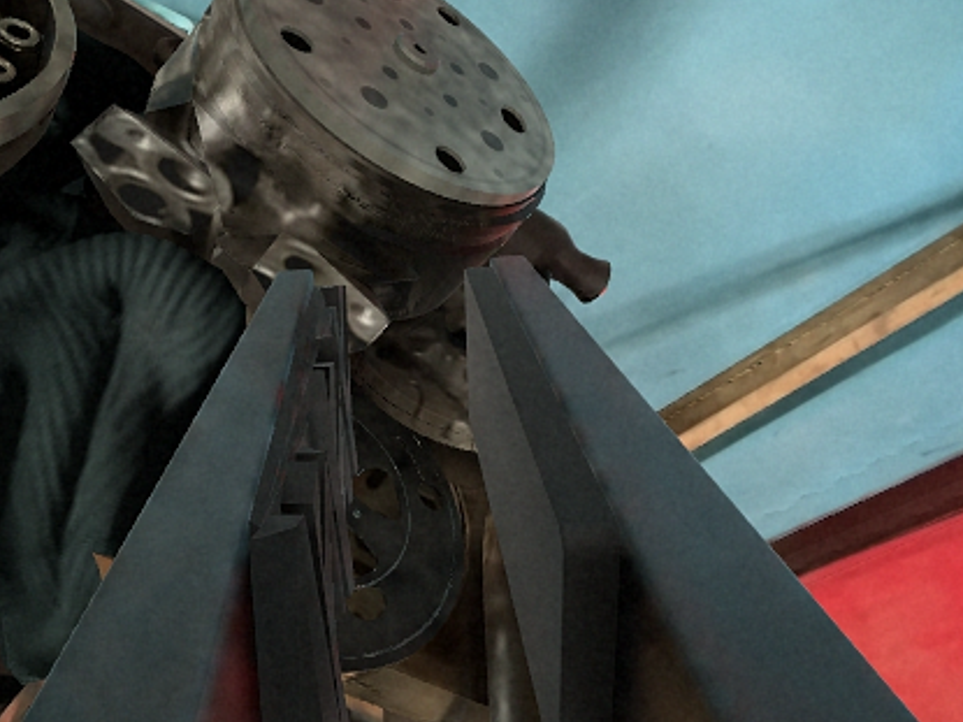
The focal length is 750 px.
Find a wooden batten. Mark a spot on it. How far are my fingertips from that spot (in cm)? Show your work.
Where the fingertips would meet: at (405, 348), depth ≈ 8.7 cm
Wooden batten: at (708, 412), depth ≈ 89.0 cm
Ahead = object depth − fingertip depth = 89.0 − 8.7 = 80.3 cm
Right of the fingertips ≈ 37.7 cm
Down from the fingertips ≈ 12.8 cm
Straight-line distance = √(ahead² + right² + down²) = √(80.3² + 37.7² + 12.8²) = 89.6 cm
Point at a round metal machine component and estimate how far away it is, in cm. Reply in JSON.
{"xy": [372, 49], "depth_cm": 22.6}
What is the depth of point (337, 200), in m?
0.207
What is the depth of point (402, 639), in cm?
21.0
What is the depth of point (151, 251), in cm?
19.9
